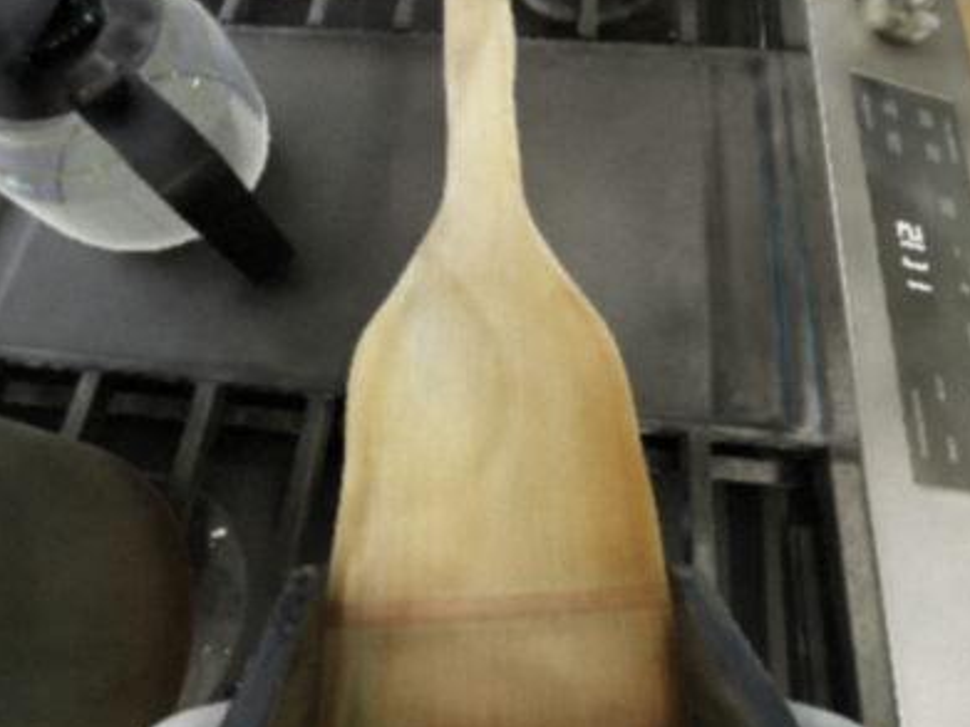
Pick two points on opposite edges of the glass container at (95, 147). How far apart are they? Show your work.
Actual size ≈ 11.5 cm
Edge pixels: (84, 242), (232, 48)
Apparent size = √((232 − 84)² + (242 − 48)²) = 244 px
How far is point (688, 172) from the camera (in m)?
0.282
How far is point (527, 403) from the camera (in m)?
0.105
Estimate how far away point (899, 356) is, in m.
0.261
